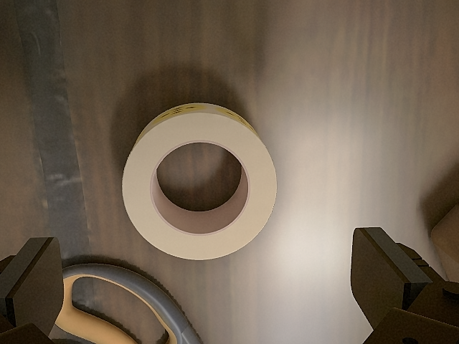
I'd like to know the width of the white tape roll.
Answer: 63 millimetres
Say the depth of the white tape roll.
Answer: 211 millimetres
